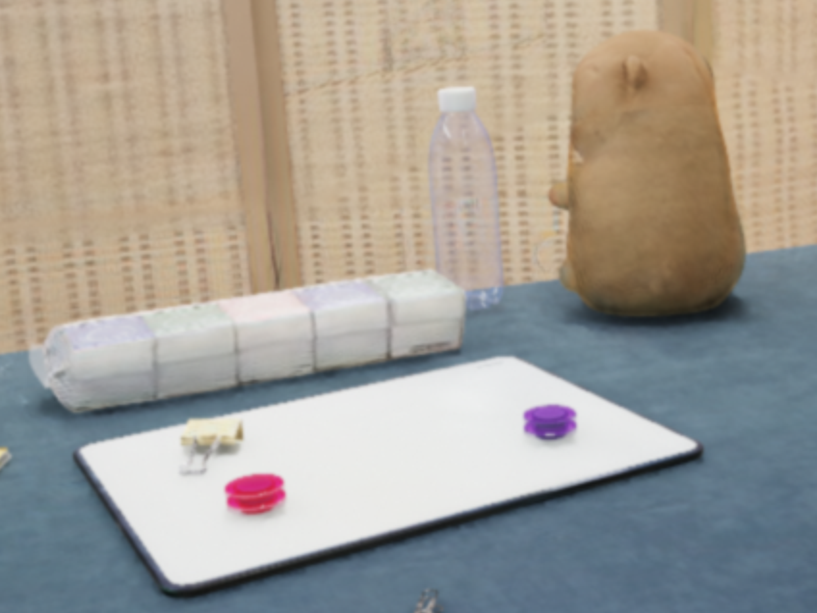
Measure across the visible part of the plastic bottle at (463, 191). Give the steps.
Physical span ≈ 15.9 cm
Edge pixels: (457, 112), (473, 310)
Span in pixels = √((473 − 457)² + (310 − 112)²) = 199 px
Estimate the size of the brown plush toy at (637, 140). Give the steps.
Physical span ≈ 21.5 cm
Edge pixels: (624, 33), (659, 315)
Span in pixels = √((659 − 624)² + (315 − 33)²) = 284 px
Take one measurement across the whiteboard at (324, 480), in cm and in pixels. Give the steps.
Physical span ≈ 30.3 cm
Edge pixels: (117, 525), (640, 414)
Span in pixels = √((640 − 117)² + (525 − 414)²) = 535 px
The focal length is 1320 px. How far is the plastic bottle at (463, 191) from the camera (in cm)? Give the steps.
Depth = focal length × physical span ÷ span in pixels = 1320 × 15.9 ÷ 199 = 105.5 cm
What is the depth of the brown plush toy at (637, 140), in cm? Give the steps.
Depth = focal length × physical span ÷ span in pixels = 1320 × 21.5 ÷ 284 = 99.9 cm
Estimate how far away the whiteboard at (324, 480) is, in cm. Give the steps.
Depth = focal length × physical span ÷ span in pixels = 1320 × 30.3 ÷ 535 = 74.8 cm
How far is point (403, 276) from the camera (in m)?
0.99
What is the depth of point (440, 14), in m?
1.50
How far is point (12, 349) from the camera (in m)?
1.49
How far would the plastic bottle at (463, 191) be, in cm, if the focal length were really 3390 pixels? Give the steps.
Depth = focal length × physical span ÷ span in pixels = 3390 × 15.9 ÷ 199 = 270.9 cm
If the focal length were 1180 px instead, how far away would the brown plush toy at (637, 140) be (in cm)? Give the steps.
Depth = focal length × physical span ÷ span in pixels = 1180 × 21.5 ÷ 284 = 89.3 cm
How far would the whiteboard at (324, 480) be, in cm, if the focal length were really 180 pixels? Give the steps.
Depth = focal length × physical span ÷ span in pixels = 180 × 30.3 ÷ 535 = 10.2 cm
